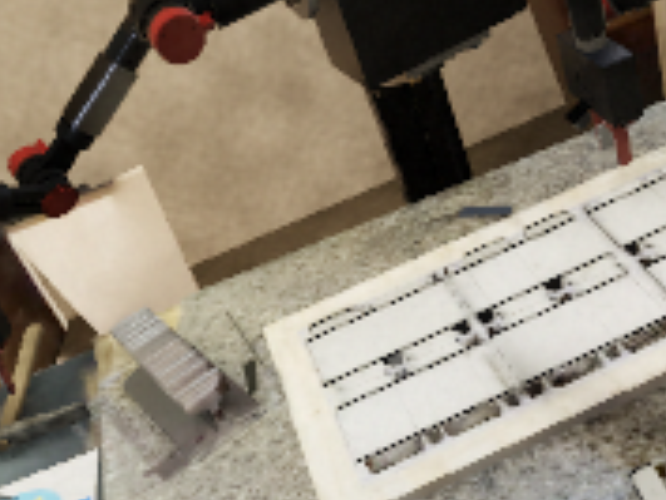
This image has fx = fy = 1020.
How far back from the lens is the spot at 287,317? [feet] 4.7 ft
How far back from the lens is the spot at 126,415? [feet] 4.6 ft
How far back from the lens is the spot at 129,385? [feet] 4.7 ft
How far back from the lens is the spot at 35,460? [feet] 4.7 ft
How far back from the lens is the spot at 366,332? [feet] 4.4 ft
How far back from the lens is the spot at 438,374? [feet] 4.0 ft
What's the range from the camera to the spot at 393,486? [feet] 3.6 ft
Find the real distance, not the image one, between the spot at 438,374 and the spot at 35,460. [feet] 2.0 ft
